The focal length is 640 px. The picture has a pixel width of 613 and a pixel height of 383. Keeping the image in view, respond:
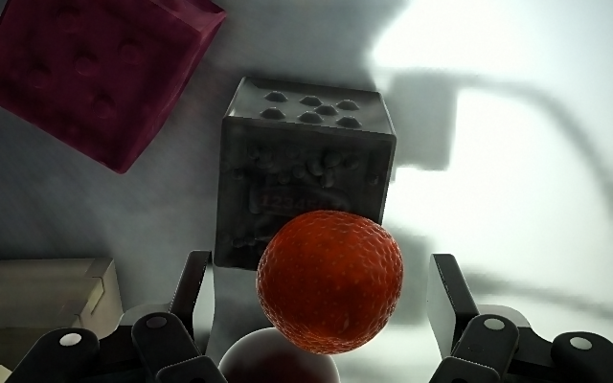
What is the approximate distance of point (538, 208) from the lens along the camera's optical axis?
0.268 m

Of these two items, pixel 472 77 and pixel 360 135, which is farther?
pixel 472 77

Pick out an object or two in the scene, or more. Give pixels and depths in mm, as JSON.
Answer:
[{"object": "small orange fruit", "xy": [302, 269], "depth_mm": 175}]

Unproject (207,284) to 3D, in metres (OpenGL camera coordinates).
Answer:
(-0.029, -0.027, -0.185)

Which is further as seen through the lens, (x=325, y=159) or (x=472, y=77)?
(x=472, y=77)

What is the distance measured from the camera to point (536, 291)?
0.284 metres

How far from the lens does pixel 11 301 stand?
25.2 centimetres

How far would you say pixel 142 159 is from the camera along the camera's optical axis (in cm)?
26.3

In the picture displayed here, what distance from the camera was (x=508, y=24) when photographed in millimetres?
238

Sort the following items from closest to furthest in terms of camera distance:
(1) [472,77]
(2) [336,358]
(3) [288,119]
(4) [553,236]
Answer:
(3) [288,119], (1) [472,77], (4) [553,236], (2) [336,358]

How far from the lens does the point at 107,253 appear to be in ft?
0.922

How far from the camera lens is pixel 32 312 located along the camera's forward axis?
0.244 meters

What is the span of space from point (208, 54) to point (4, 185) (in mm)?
105

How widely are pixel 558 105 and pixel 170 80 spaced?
151 millimetres

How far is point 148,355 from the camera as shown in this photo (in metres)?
0.142

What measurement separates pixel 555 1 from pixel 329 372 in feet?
0.555

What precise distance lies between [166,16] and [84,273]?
13.0cm

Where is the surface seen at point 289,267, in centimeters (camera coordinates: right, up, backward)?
(-0.5, -2.1, -17.7)
